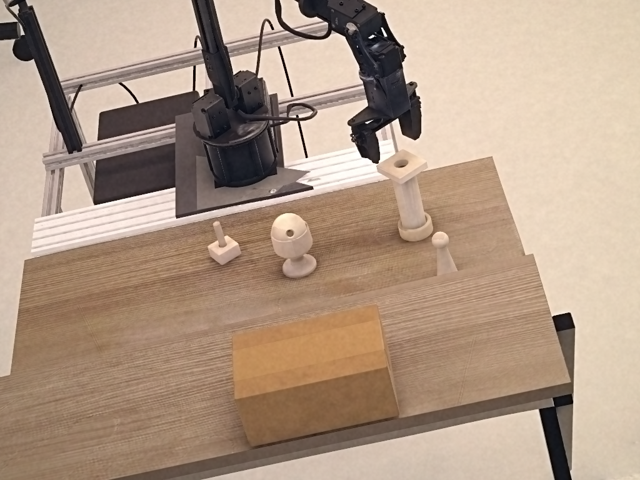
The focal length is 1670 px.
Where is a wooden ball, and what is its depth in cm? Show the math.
Position in the image: (294, 222)
Endpoints: (272, 227), (306, 227)
Apparent size = 306 − 272 = 34 px
Real size ≈ 4.1 cm
Depth = focal length × real size ÷ apparent size = 1670 × 4.1 ÷ 34 = 201.4 cm
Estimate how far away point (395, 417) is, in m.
1.605
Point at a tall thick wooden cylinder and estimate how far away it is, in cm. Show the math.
Position in the image: (411, 202)
Endpoints: (398, 205), (421, 200)
Apparent size = √((421 − 398)² + (205 − 200)²) = 24 px
Real size ≈ 2.9 cm
Depth = focal length × real size ÷ apparent size = 1670 × 2.9 ÷ 24 = 201.8 cm
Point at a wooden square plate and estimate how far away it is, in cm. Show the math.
Position in the image: (402, 173)
Endpoints: (385, 176), (418, 156)
Apparent size = √((418 − 385)² + (176 − 156)²) = 39 px
Real size ≈ 4.6 cm
Depth = focal length × real size ÷ apparent size = 1670 × 4.6 ÷ 39 = 197.0 cm
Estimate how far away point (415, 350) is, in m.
1.677
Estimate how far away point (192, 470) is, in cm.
162.4
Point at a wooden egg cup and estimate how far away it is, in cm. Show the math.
Position in the image: (299, 267)
Endpoints: (280, 256), (311, 246)
Apparent size = √((311 − 280)² + (256 − 246)²) = 33 px
Real size ≈ 3.9 cm
Depth = focal length × real size ÷ apparent size = 1670 × 3.9 ÷ 33 = 197.4 cm
